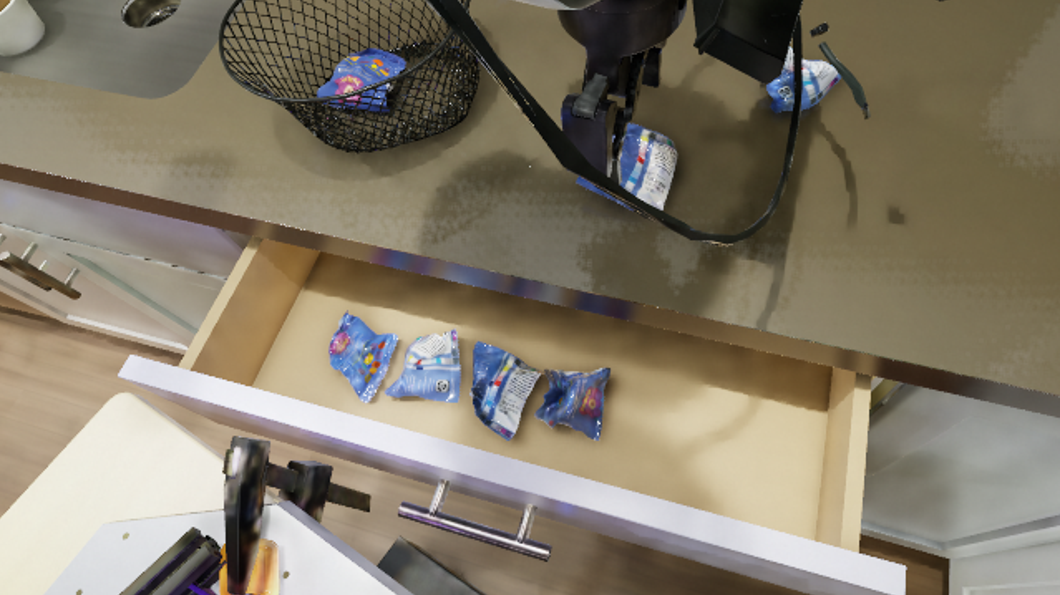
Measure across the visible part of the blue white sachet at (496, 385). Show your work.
True span ≈ 6.9 cm
Endpoints: (479, 420), (512, 353)
Span in the image = √((512 − 479)² + (420 − 353)²) = 75 px
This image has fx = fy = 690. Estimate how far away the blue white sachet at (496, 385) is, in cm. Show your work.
Distance from the camera = focal length × true span / span in the image = 690 × 6.9 / 75 = 63.5 cm
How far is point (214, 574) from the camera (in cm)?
46.1
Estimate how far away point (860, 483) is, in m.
0.497
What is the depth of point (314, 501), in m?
0.565
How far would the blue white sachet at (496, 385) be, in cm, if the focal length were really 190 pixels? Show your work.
Distance from the camera = focal length × true span / span in the image = 190 × 6.9 / 75 = 17.5 cm
